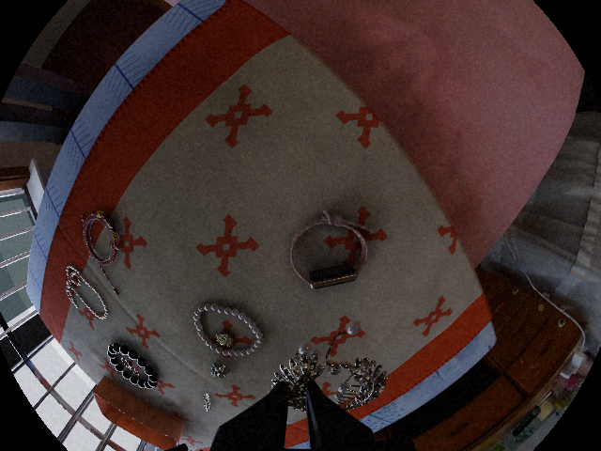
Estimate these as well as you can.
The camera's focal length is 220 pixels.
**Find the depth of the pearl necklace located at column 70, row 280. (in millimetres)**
189 millimetres

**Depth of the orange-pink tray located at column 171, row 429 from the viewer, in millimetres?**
224 millimetres

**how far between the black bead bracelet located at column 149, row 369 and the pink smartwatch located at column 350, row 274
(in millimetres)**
301 millimetres

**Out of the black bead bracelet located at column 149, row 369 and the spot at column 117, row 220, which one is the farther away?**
the black bead bracelet located at column 149, row 369

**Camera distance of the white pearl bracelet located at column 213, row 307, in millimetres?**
200 millimetres

